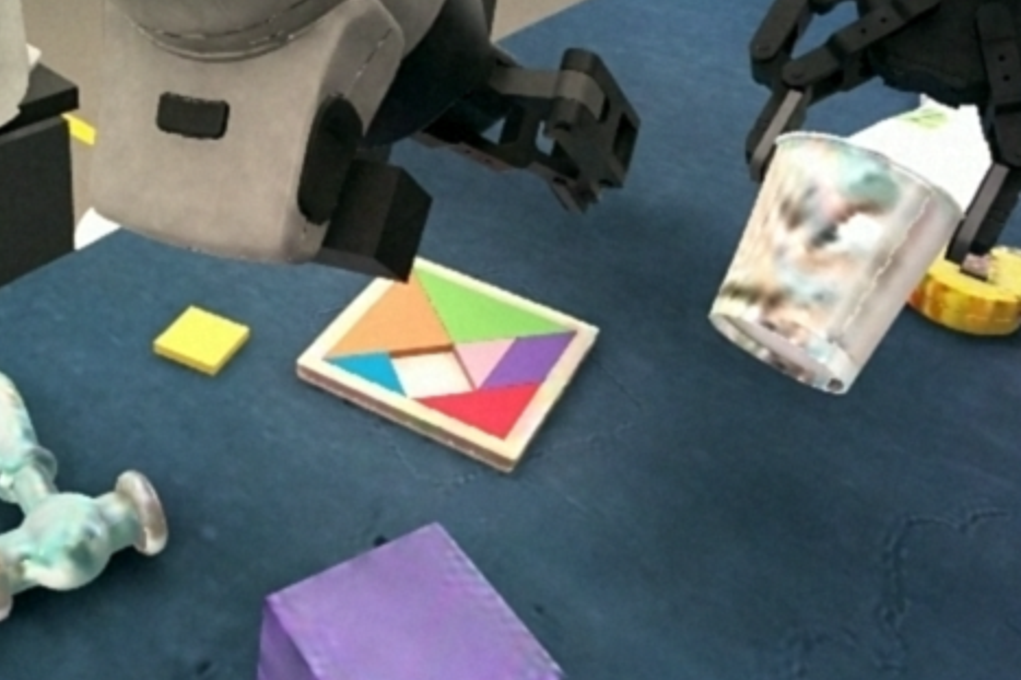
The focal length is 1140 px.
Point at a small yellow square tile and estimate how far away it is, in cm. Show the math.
Location: (200, 337)
Endpoints: (170, 327), (233, 353)
Apparent size = sqrt((233 - 170)^2 + (353 - 327)^2) = 68 px
True size ≈ 3.6 cm
Distance from the camera = focal length * true size / apparent size = 1140 * 3.6 / 68 = 60.4 cm
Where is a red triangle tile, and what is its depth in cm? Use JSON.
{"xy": [471, 405], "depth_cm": 55.4}
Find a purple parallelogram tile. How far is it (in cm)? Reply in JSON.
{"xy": [523, 359], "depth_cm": 58.7}
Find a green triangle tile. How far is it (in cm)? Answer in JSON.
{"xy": [464, 302], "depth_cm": 62.4}
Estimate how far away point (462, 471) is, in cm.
52.9
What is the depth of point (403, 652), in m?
0.364
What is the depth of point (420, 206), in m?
0.308
